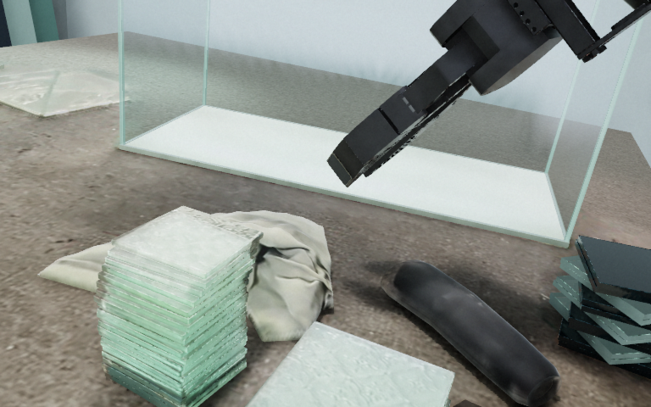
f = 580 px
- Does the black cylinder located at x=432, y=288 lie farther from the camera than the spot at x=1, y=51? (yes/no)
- no
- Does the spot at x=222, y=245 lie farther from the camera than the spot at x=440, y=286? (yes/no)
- no
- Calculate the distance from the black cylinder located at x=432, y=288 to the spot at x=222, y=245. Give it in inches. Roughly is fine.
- approx. 7 inches
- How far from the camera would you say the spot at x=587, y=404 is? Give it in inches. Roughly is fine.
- approx. 17 inches
